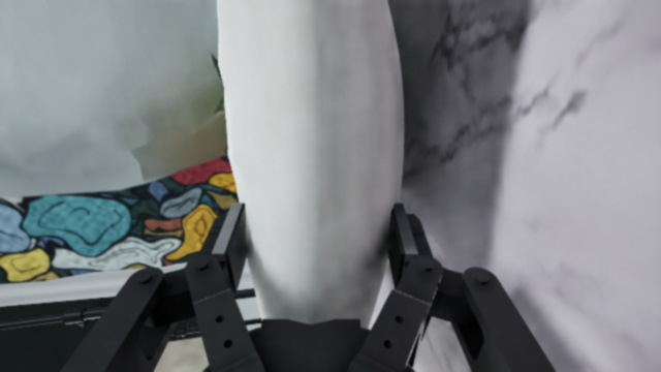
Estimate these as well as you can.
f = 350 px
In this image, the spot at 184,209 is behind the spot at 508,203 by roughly 695 mm.
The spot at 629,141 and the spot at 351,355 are 91 mm apart.
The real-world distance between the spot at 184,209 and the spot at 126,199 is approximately 127 mm.
